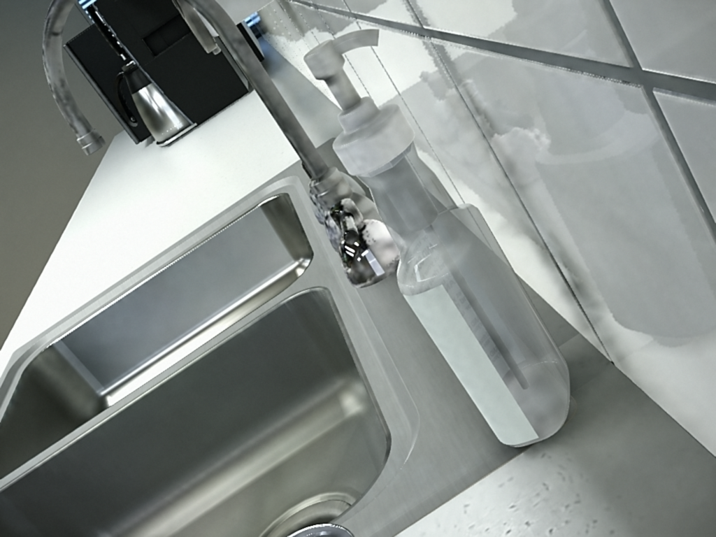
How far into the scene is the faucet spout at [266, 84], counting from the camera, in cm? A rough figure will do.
77 centimetres
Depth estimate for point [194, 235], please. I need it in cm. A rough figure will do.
121 centimetres
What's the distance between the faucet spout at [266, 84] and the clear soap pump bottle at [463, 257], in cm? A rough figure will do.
44 centimetres
